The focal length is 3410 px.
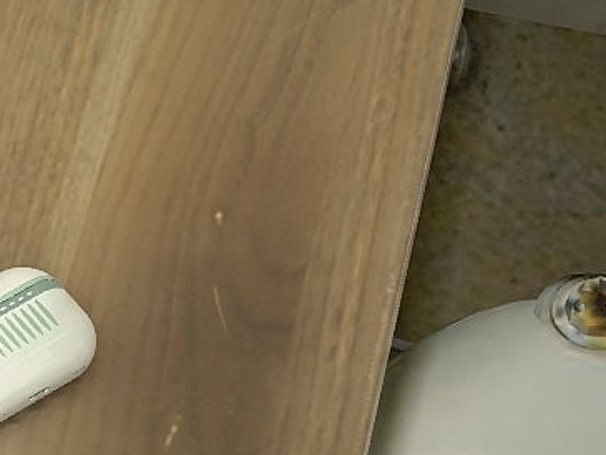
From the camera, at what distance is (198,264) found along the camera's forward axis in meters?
1.151

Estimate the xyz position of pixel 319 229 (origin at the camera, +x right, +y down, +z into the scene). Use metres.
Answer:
(0.006, 0.001, 1.163)

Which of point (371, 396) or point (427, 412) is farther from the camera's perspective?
point (427, 412)

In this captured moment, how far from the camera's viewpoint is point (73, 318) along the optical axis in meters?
1.110

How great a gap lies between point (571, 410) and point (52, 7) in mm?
599

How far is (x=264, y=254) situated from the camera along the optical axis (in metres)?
1.156

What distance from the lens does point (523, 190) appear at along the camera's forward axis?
2.303 m

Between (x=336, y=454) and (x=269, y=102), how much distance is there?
14.9 centimetres

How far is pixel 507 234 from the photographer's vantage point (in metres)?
2.279

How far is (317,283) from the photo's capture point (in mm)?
1150

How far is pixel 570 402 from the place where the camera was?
1747 mm

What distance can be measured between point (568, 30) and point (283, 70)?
1.205 meters

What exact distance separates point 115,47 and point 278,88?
0.197 feet

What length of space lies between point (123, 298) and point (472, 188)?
1174 mm

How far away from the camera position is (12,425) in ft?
3.632

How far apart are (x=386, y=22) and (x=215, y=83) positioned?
68mm

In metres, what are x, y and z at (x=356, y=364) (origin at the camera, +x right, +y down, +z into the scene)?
(0.018, 0.045, 1.130)

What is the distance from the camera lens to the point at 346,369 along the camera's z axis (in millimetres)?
1128

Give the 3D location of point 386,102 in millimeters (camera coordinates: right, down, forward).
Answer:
(29, -44, 1200)
